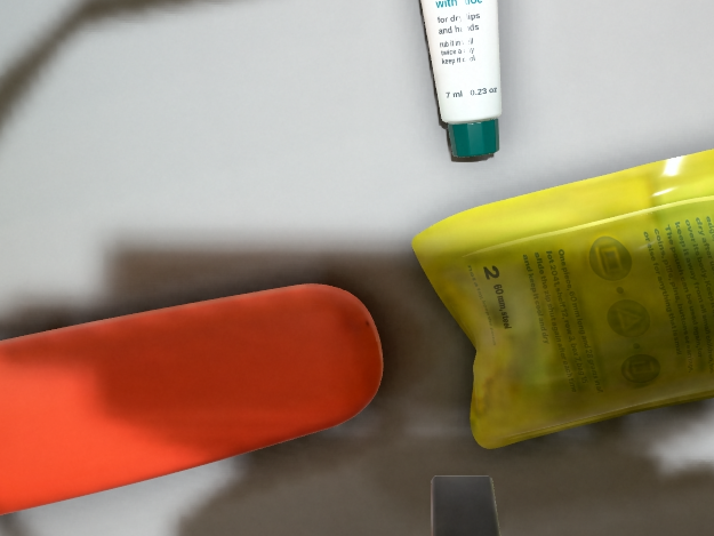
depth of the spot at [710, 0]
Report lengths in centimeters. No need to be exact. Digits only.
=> 32
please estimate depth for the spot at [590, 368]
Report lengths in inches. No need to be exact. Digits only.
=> 13
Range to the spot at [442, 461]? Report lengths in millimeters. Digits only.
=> 357
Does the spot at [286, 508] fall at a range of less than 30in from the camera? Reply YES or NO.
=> YES
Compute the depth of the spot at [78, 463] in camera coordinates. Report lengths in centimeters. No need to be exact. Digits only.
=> 34
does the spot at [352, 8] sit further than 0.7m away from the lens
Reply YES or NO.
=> NO
